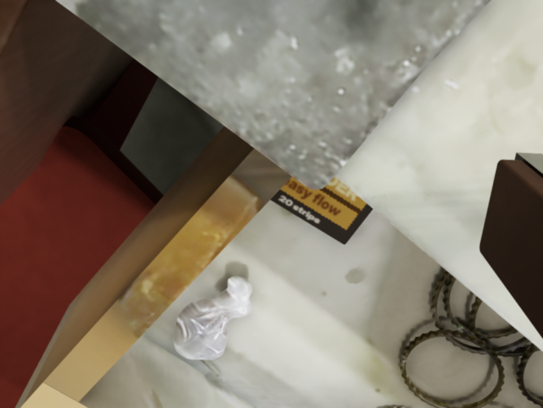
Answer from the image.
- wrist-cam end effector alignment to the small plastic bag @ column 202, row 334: 32 mm left / 176 mm down
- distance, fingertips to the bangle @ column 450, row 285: 292 mm
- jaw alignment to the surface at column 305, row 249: 29 mm right / 130 mm down
